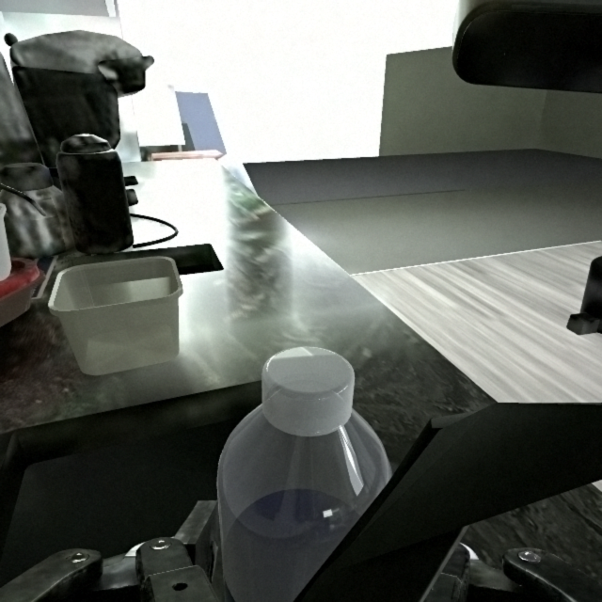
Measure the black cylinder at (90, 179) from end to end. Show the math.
Actual size ≈ 19.2 cm
Endpoints: (83, 133), (103, 253)
Size in the image = √((103 − 83)² + (253 − 133)²) = 122 px
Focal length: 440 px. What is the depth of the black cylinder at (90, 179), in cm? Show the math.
Depth = focal length × actual size ÷ size in the image = 440 × 19.2 ÷ 122 = 69.2 cm
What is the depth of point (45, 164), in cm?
92.7
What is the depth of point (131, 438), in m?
0.415
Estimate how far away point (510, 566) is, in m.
0.104
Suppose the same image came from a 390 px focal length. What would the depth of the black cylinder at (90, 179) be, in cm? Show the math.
Depth = focal length × actual size ÷ size in the image = 390 × 19.2 ÷ 122 = 61.4 cm
